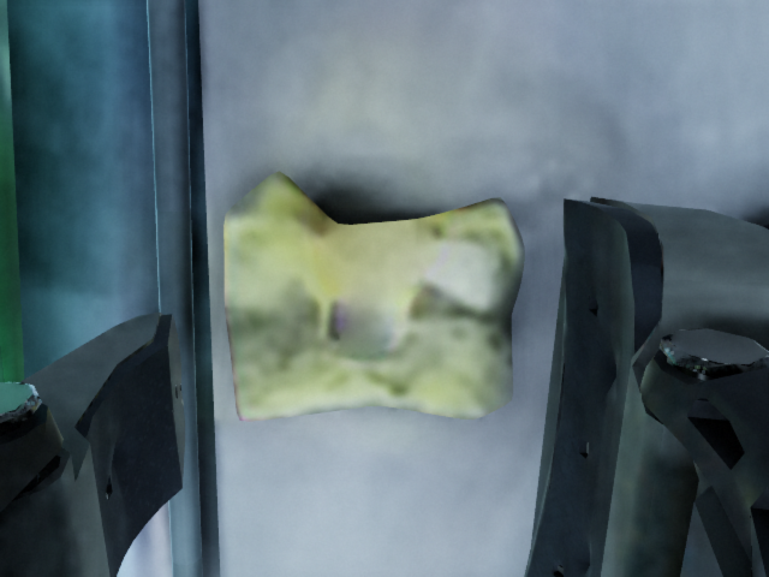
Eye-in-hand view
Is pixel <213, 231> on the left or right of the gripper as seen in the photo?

Should be left.

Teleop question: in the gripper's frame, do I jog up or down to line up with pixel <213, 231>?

You'd move up.

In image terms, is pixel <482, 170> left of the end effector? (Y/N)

N

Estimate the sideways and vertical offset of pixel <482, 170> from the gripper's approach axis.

You'd move 0.8 inches right and 1.1 inches up.

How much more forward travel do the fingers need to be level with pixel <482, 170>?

0.4 inches.

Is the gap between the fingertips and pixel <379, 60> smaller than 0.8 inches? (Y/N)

N

